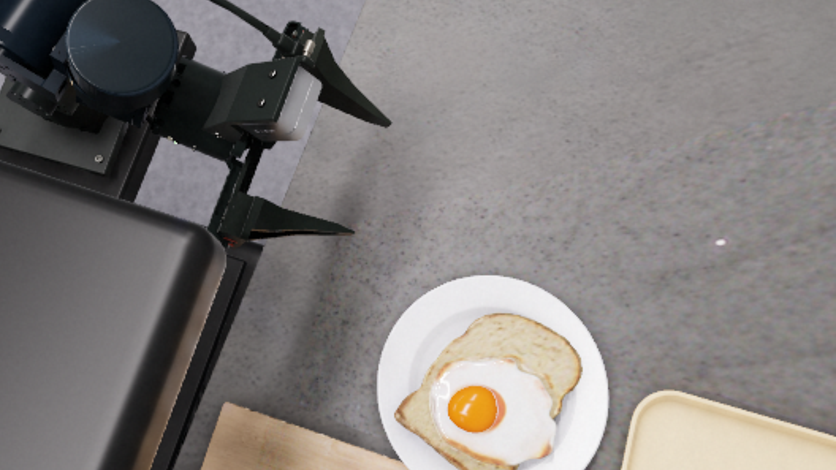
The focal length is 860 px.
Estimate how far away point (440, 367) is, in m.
0.760
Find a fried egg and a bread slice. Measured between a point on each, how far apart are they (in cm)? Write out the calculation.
Fried egg: at (469, 405), depth ≈ 73.2 cm
Bread slice: at (537, 341), depth ≈ 76.4 cm
Gap across the image ≈ 8.2 cm
Depth gap = 76.4 - 73.2 = 3.2 cm
Distance = √(gap across the image² + depth gap²) = √(8.2² + 3.2²) = 8.8 cm
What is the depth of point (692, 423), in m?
0.755
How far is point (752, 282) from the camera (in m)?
0.787
